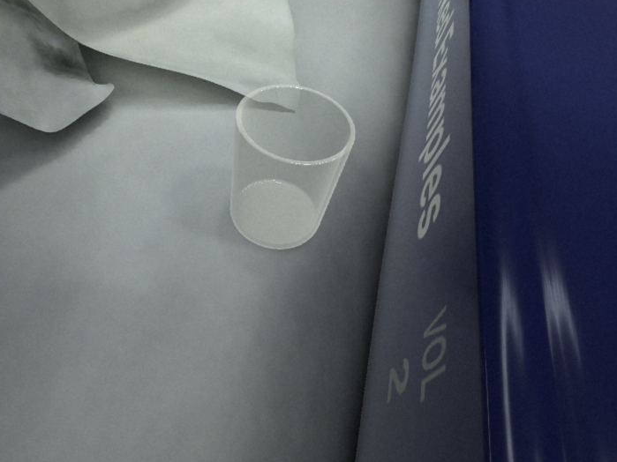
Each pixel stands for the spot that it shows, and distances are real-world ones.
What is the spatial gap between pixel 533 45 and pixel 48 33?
113 millimetres

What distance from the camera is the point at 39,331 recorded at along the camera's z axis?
2.88 inches

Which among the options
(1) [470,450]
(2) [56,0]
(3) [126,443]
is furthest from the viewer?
(2) [56,0]

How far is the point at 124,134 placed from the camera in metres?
0.107

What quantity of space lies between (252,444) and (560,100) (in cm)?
8.3

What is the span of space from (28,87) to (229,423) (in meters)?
0.090

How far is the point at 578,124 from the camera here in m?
0.074

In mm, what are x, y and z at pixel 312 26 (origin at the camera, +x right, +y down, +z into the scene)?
(1, -81, 162)

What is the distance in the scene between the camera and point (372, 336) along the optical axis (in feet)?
0.286

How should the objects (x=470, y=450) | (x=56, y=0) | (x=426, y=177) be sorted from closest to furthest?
(x=470, y=450) < (x=426, y=177) < (x=56, y=0)

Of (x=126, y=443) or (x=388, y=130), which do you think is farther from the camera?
(x=388, y=130)

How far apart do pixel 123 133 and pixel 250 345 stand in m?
0.068

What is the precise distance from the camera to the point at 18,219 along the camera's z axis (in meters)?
0.086

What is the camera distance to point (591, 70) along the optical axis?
87 mm

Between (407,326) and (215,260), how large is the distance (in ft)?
0.144

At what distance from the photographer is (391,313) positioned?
8.0 centimetres

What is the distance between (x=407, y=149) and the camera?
0.378ft

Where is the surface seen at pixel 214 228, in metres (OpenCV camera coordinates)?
(-0.023, -0.001, 0.096)

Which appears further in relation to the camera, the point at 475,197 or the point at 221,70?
the point at 221,70

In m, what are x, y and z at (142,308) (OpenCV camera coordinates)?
(-0.034, 0.016, 0.080)

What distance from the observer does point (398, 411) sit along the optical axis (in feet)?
0.202

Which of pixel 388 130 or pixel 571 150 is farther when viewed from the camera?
pixel 388 130

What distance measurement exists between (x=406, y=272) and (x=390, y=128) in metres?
0.068
